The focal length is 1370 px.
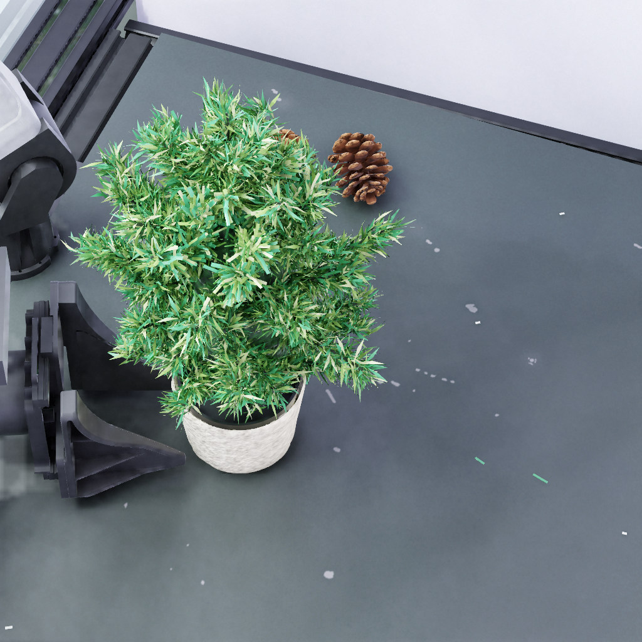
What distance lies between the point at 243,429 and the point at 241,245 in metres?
0.202

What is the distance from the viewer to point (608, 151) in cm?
119.9

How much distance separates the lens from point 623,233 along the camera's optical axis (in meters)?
1.099

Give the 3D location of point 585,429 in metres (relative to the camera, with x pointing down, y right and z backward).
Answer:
(0.079, 0.192, -0.989)

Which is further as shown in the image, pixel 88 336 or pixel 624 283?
pixel 624 283

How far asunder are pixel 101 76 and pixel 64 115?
63 mm

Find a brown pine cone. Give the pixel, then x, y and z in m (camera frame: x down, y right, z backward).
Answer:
[358,158], at (-0.129, 0.030, -1.087)

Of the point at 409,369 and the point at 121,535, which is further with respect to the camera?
the point at 409,369

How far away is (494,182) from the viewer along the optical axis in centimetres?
112.8

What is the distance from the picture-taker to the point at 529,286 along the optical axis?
1.065m

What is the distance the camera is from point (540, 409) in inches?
39.32

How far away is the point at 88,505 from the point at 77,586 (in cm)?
6.1

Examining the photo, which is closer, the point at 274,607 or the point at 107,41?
the point at 274,607

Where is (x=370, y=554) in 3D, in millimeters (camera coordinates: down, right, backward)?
(158, 33, -926)

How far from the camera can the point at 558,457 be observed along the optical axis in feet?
3.199

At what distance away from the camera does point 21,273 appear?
1048 millimetres

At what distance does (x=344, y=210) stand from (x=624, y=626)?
39.8 cm

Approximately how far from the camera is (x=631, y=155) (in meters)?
1.197
